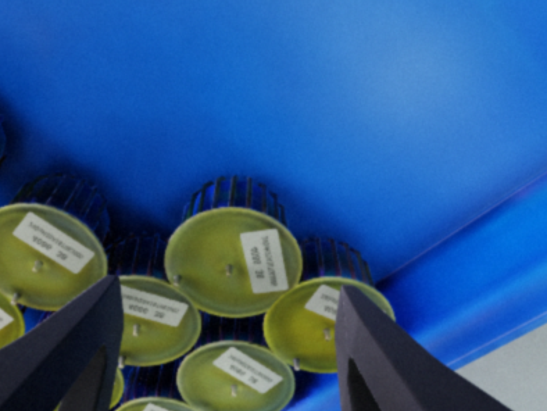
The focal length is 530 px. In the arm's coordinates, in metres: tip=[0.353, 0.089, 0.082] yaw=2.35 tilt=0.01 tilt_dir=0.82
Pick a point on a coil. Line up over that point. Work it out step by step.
Coil: at (239, 249)
Spot straight below the gripper: (231, 242)
Gap right in the picture ≈ 0.003 m
Gap up in the picture ≈ -0.001 m
Picture right, in the arm's axes = (cos(yaw), sin(yaw)) = (cos(2.35), sin(2.35)) = (-0.703, 0.711)
Picture up, in the arm's axes = (-sin(yaw), cos(yaw)) = (-0.711, -0.703)
Move = gap right × picture right + gap up × picture up = 0.003 × (-0.703, 0.711) + (-0.001) × (-0.711, -0.703) = (-0.001, 0.003) m
Goal = tip + move = (0.353, 0.089) + (-0.001, 0.003) = (0.352, 0.092) m
Distance to move = √((-0.001)² + 0.003²) = 0.003 m
Lined up already (within 0.02 m)? 0.003 < 0.02, so yes
